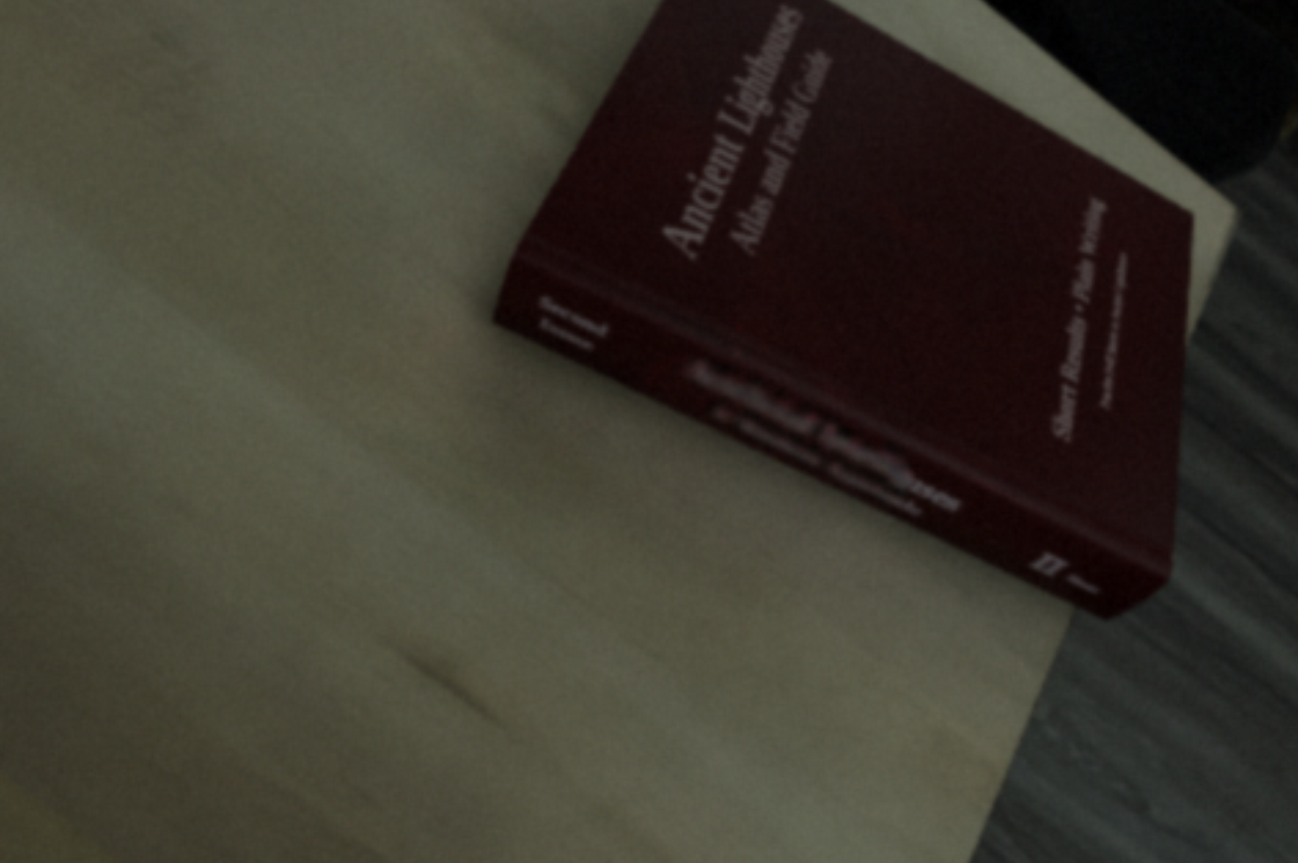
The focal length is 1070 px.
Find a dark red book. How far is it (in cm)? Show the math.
Pixel: (878, 350)
Edge pixels: (591, 121), (1182, 416)
Size in the image = sqrt((1182 - 591)^2 + (416 - 121)^2) = 661 px
Actual size: about 24.0 cm
Depth = focal length * actual size / size in the image = 1070 * 24.0 / 661 = 38.9 cm
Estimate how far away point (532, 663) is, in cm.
30.2
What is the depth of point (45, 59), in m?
0.324
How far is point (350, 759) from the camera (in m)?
0.272
